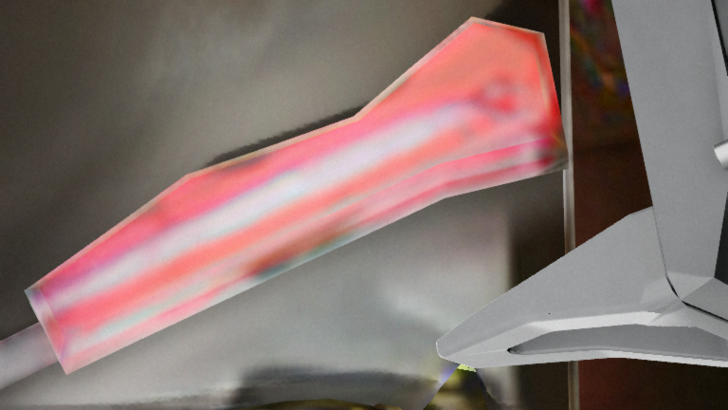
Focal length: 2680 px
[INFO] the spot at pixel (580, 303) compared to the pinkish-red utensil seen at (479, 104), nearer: spot at pixel (580, 303)
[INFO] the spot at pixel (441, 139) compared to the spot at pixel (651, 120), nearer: spot at pixel (651, 120)
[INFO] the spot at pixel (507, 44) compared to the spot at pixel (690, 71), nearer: spot at pixel (690, 71)
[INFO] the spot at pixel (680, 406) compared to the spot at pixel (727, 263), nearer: spot at pixel (727, 263)
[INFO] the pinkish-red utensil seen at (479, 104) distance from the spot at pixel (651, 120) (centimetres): 22.6
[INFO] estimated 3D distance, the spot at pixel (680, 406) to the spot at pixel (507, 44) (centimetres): 39.1
